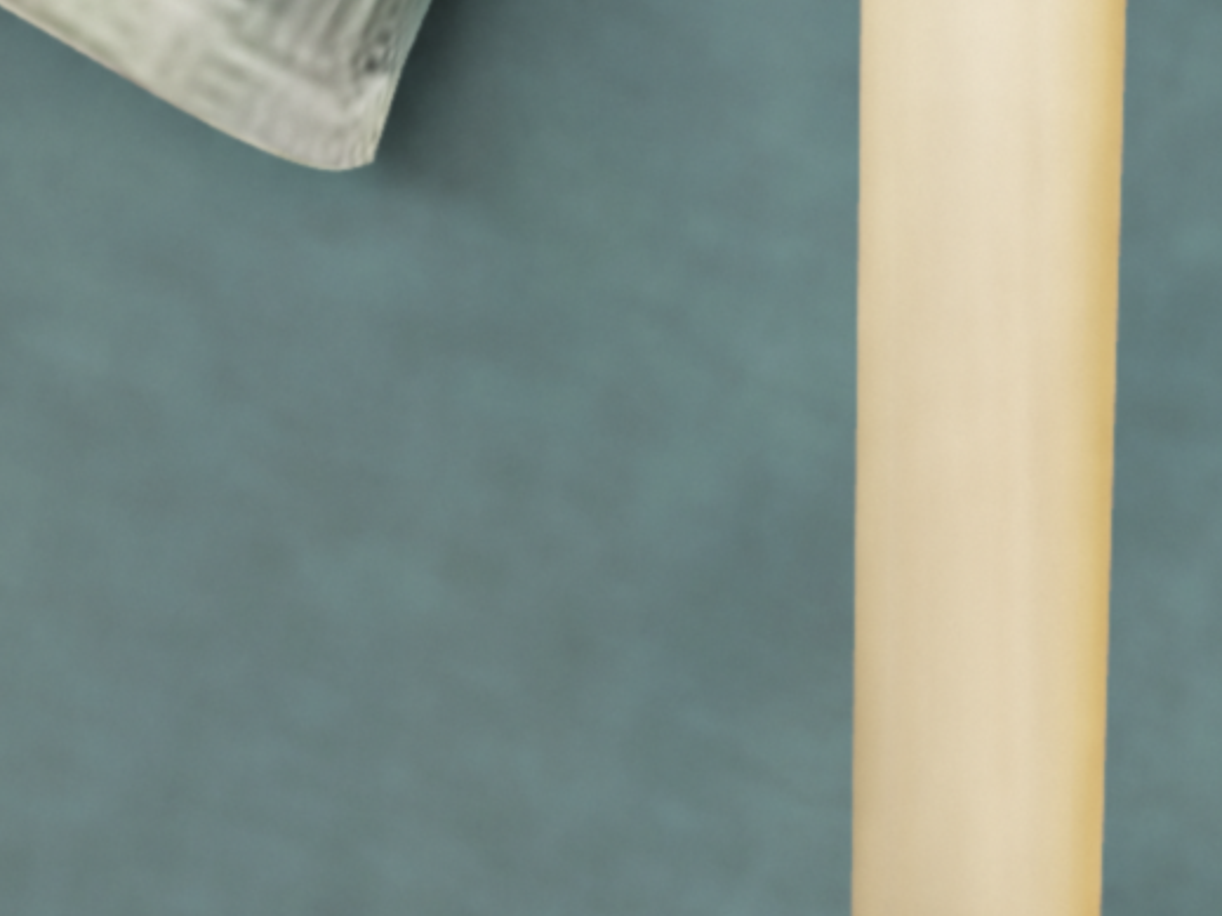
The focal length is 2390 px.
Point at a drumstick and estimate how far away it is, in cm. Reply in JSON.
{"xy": [961, 64], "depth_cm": 13.3}
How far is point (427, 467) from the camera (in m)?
0.28
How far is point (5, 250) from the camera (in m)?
0.28
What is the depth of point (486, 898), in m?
0.29
